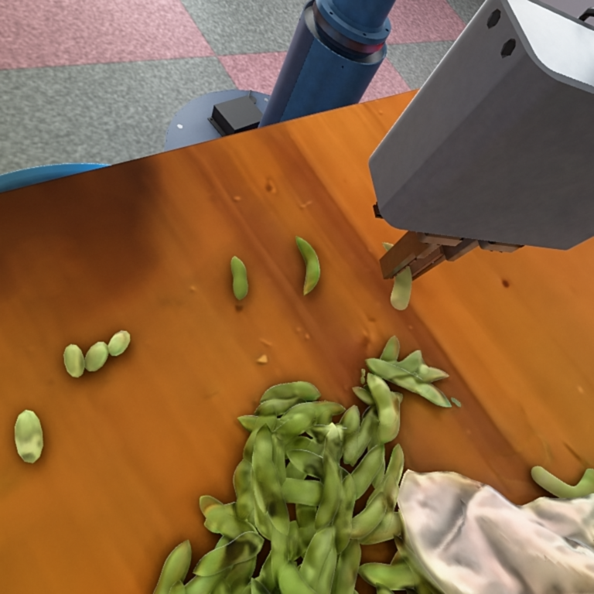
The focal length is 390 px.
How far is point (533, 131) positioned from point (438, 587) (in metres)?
0.237

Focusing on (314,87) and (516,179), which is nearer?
(516,179)

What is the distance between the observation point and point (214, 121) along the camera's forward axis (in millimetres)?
980

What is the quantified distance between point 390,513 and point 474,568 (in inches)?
2.02

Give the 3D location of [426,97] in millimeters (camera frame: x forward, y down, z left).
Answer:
(158, -81, -52)

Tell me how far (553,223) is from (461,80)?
0.328 ft

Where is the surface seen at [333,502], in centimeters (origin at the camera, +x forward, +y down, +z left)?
(21.5, 11.4, -2.0)

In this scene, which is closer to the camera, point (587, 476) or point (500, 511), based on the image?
point (500, 511)

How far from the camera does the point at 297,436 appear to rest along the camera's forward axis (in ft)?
0.772

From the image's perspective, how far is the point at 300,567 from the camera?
0.209 m

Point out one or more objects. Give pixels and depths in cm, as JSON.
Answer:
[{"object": "green bean pod", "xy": [400, 281], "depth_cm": 27.0}]

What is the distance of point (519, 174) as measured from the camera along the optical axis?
0.157m

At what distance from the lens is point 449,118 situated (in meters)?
0.145

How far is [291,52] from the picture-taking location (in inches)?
27.05

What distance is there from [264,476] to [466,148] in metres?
0.177

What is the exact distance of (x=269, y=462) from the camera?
0.204 metres

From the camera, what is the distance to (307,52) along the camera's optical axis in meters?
0.654

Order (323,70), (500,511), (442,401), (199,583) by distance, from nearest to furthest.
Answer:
(199,583) < (500,511) < (442,401) < (323,70)
